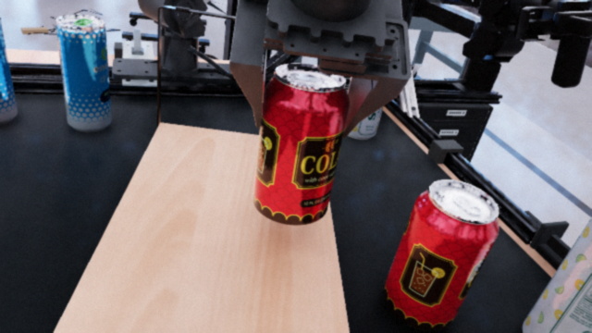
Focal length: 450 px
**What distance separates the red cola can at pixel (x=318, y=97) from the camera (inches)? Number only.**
12

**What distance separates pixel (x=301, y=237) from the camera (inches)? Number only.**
16

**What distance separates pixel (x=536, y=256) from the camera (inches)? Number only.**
20

